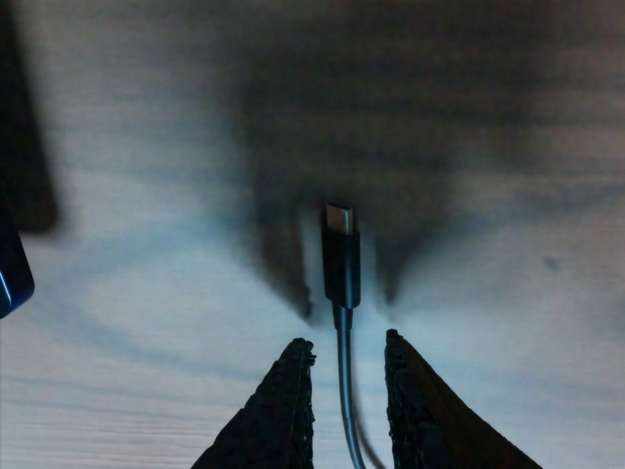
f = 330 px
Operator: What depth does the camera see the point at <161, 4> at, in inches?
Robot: 2.8
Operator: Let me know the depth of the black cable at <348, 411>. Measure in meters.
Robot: 0.109
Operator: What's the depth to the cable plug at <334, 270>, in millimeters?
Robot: 90
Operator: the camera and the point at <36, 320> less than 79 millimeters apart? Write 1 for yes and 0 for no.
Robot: 0
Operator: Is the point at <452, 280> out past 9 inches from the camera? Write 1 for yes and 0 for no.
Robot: 0
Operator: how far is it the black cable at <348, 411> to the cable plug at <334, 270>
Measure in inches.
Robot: 2.1
